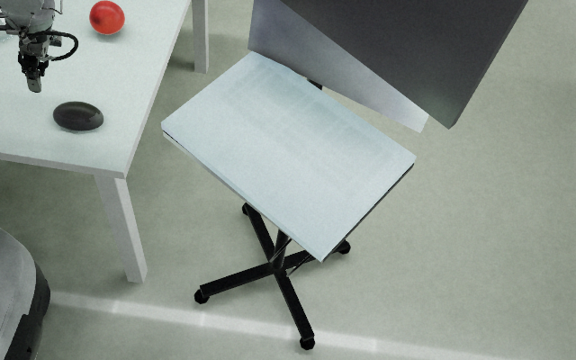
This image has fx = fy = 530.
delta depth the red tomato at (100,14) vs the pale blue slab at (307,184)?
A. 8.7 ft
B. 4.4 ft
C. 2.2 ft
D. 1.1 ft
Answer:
D
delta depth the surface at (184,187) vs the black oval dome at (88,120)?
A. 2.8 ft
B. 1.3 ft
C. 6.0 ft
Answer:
A
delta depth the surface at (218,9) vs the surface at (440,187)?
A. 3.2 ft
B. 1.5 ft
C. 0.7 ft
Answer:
B
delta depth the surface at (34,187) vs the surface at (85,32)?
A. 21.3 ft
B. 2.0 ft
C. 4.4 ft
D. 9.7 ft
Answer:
B
